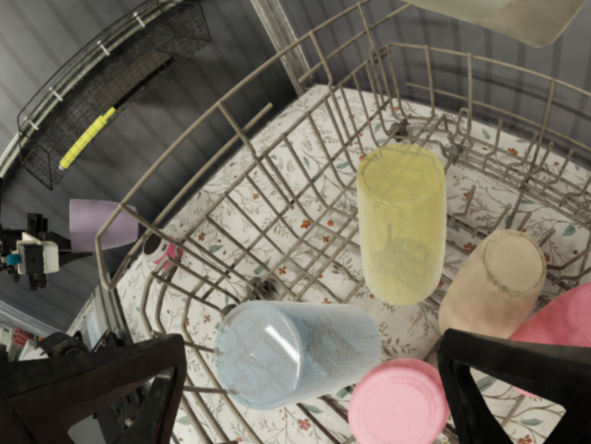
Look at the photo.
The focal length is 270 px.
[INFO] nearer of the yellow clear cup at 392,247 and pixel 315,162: The yellow clear cup at 392,247.
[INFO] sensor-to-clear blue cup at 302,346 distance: 13.1 cm.
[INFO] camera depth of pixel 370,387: 13.7 cm.
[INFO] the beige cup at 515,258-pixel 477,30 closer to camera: The beige cup at 515,258.
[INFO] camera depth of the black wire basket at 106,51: 35.6 cm.
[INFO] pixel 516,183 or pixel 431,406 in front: Pixel 431,406.
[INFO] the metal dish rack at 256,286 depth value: 34.1 cm.
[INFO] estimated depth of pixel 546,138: 31.8 cm.
